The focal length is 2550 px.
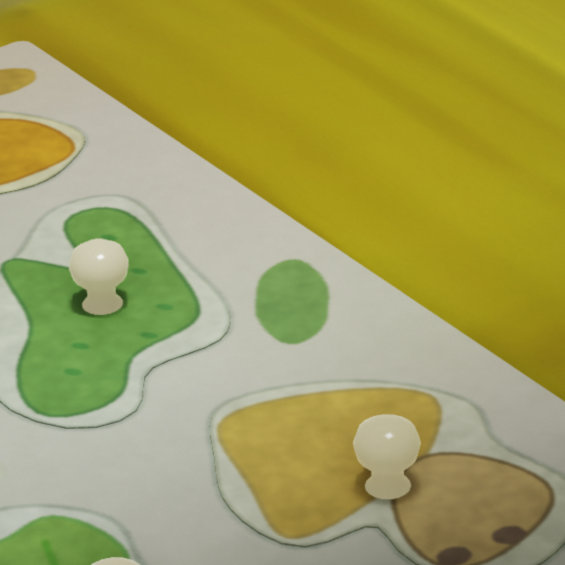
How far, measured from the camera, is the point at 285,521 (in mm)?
433

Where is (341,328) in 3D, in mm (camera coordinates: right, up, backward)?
(11, -9, -483)

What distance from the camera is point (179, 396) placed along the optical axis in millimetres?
466

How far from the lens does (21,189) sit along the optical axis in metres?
0.53

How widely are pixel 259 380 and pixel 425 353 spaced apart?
0.103ft

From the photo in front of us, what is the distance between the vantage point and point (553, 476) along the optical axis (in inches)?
17.34

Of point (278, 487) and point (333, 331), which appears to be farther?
point (333, 331)

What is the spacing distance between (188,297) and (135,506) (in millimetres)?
66

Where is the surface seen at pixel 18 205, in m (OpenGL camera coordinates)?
(-0.055, 0.016, -0.528)

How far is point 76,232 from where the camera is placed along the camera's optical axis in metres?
0.52

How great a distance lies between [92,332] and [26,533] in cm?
6.2

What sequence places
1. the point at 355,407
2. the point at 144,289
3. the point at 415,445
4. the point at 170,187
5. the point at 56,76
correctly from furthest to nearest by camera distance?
the point at 56,76 > the point at 170,187 > the point at 144,289 > the point at 355,407 > the point at 415,445

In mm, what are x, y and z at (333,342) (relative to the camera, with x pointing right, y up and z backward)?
(10, -11, -479)

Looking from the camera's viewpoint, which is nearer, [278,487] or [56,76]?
[278,487]

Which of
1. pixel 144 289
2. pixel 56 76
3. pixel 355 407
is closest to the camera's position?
pixel 355 407

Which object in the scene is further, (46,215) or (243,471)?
(46,215)

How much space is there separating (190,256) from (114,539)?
0.301 ft

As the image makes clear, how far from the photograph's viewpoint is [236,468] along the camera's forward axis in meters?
0.45

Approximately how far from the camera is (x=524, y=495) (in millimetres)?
436

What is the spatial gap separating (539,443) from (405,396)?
1.09 inches

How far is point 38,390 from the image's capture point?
1.540 ft

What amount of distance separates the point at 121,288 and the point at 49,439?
51 millimetres

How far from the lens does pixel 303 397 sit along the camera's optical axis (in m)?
0.46
